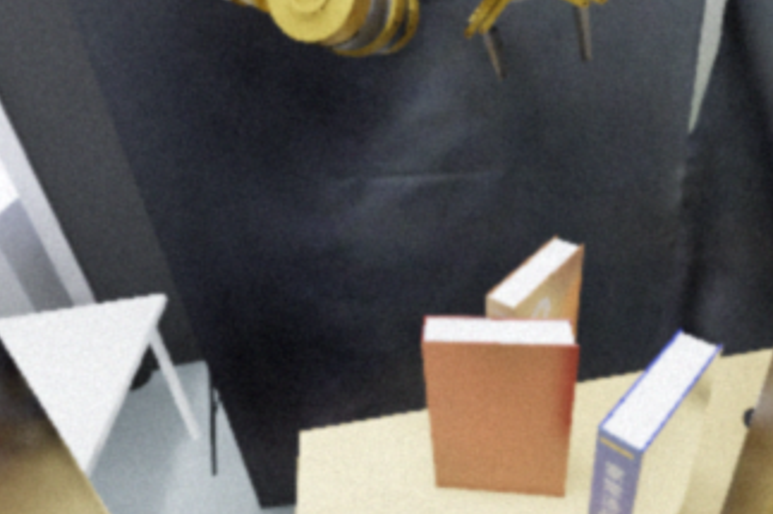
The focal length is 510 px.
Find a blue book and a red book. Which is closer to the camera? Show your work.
Blue book: at (625, 484), depth ≈ 42.6 cm
Red book: at (491, 388), depth ≈ 55.1 cm
Compare the depths: 42.6 < 55.1
Answer: blue book
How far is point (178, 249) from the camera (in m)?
1.000
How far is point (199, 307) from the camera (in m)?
1.070
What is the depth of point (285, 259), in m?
1.034
